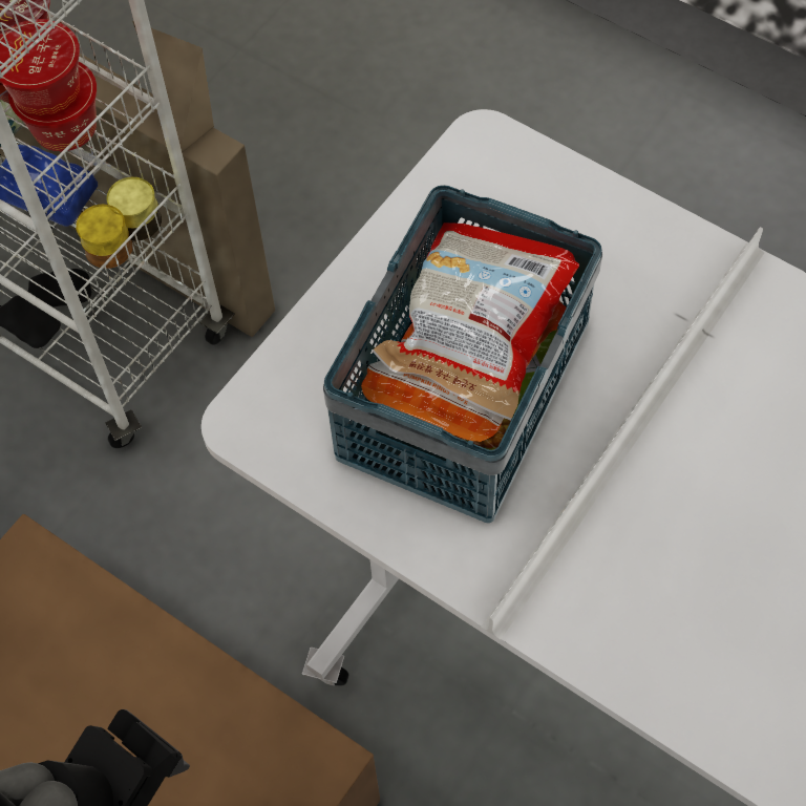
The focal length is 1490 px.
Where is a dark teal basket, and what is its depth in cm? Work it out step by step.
Location: (420, 465)
Edges: (392, 484), (524, 209)
Size in pixels = sqrt((524 - 392)^2 + (484 - 209)^2) = 305 px
Actual size ≈ 33.8 cm
Distance from the camera = focal length * actual size / size in pixels = 1490 * 33.8 / 305 = 165.1 cm
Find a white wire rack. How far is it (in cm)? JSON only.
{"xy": [49, 82], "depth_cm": 193.2}
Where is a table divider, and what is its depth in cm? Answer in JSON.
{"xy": [563, 534], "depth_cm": 163.7}
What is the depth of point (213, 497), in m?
2.49
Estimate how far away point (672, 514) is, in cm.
165.0
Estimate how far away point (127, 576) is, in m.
2.43
